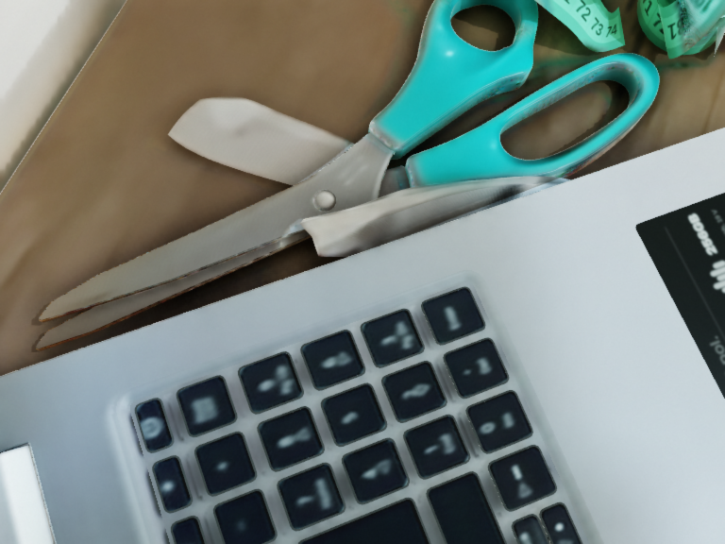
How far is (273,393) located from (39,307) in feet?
0.254

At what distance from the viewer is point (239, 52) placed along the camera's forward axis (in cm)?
26.9

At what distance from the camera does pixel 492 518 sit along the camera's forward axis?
0.210 metres

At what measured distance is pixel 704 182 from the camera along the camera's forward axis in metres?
0.247

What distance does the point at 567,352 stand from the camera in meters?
0.227

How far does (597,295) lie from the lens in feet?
0.764

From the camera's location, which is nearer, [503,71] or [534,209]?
[534,209]

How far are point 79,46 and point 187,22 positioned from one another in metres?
0.054

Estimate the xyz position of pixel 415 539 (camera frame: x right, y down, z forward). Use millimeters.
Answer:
(14, 70, 207)

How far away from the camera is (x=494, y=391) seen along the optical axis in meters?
0.222

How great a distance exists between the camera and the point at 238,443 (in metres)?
0.212

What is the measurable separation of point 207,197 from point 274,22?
69mm

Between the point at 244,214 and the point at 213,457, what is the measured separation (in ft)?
0.242

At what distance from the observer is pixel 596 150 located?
25.4 cm

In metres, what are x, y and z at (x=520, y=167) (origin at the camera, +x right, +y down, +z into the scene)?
(0.050, -0.033, 0.250)

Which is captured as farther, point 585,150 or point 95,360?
point 585,150

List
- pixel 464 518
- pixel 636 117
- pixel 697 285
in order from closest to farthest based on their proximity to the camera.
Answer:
pixel 464 518, pixel 697 285, pixel 636 117
